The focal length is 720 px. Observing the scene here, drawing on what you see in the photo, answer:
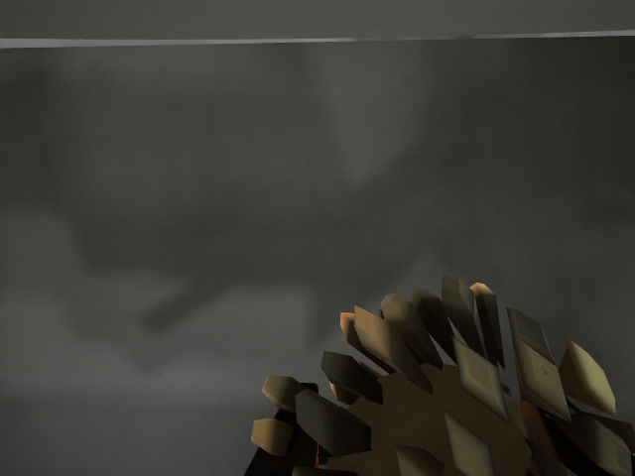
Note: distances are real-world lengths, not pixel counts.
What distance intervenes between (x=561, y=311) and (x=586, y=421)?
0.292ft

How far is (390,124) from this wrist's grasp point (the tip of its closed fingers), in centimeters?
7.5

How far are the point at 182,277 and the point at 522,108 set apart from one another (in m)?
0.09

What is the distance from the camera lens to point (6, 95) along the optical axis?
176mm

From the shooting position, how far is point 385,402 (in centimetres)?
9.8

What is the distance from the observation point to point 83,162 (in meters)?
0.18

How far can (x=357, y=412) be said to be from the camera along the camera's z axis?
100 mm

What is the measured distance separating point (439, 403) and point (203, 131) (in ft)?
0.33

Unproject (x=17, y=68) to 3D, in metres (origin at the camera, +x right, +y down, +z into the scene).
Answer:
(-0.073, -0.041, 0.174)

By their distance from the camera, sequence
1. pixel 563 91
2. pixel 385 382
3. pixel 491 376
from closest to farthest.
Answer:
1. pixel 491 376
2. pixel 385 382
3. pixel 563 91

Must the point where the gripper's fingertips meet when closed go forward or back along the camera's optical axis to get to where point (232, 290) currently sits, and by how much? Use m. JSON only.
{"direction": "forward", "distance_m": 0.065}

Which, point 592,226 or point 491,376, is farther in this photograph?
point 592,226

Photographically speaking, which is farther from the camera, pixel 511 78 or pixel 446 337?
pixel 511 78

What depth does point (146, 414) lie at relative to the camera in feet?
0.62

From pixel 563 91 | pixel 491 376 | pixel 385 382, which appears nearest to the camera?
pixel 491 376

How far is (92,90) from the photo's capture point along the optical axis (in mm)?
173

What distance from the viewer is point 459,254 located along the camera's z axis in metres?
0.17

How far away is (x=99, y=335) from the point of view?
0.19 meters

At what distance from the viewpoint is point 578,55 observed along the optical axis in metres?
0.16

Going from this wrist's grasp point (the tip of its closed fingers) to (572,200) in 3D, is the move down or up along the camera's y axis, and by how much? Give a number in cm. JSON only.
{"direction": "up", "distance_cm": 3.5}

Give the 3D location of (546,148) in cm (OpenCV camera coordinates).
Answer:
(5.2, -2.1, 16.5)

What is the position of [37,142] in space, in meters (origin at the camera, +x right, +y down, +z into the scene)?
(-0.069, -0.024, 0.177)

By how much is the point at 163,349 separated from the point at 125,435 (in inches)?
1.07

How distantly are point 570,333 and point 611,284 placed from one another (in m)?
0.01

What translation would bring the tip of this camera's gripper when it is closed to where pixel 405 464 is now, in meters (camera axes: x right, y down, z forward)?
(-0.004, 0.000, -0.032)

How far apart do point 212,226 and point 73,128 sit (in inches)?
1.63
